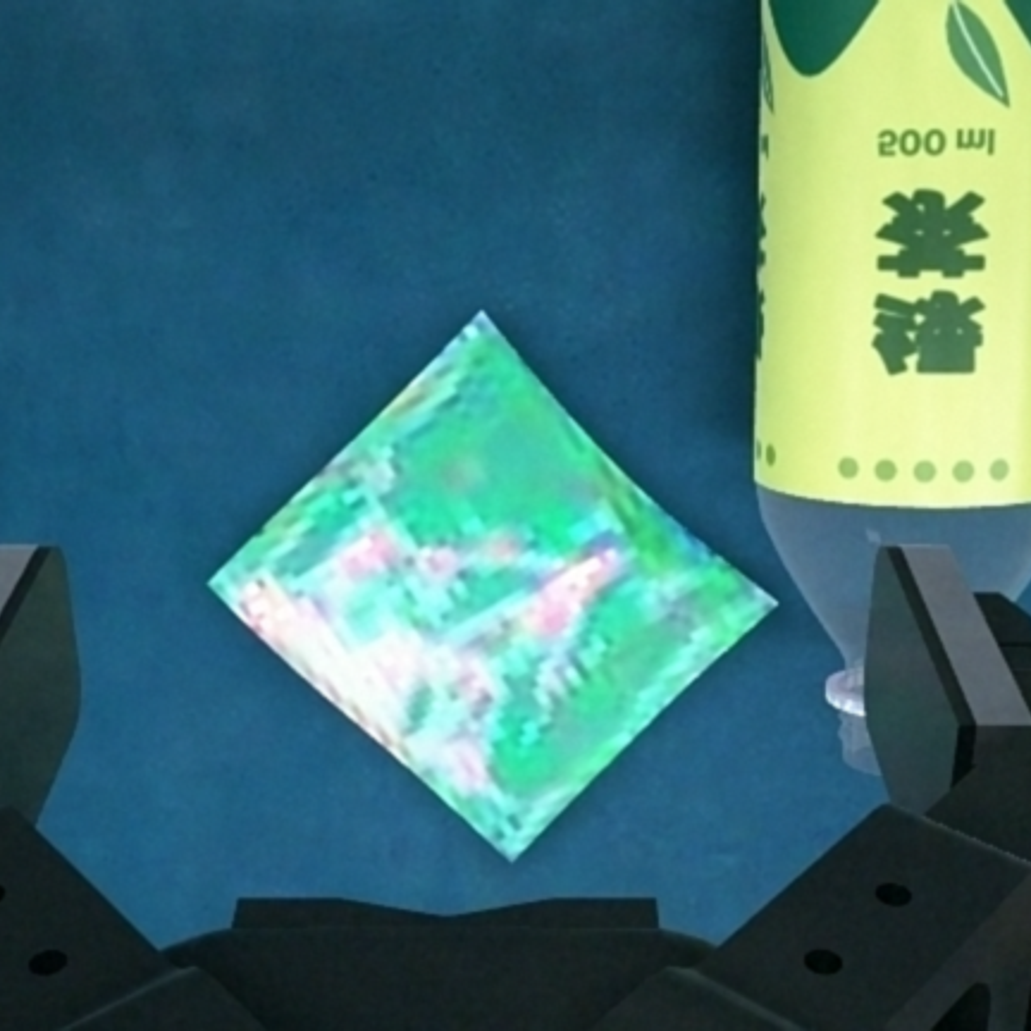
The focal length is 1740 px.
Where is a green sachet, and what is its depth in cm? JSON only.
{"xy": [380, 576], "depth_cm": 41.0}
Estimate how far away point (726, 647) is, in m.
0.413
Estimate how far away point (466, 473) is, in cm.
40.6
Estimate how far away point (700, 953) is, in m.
0.122
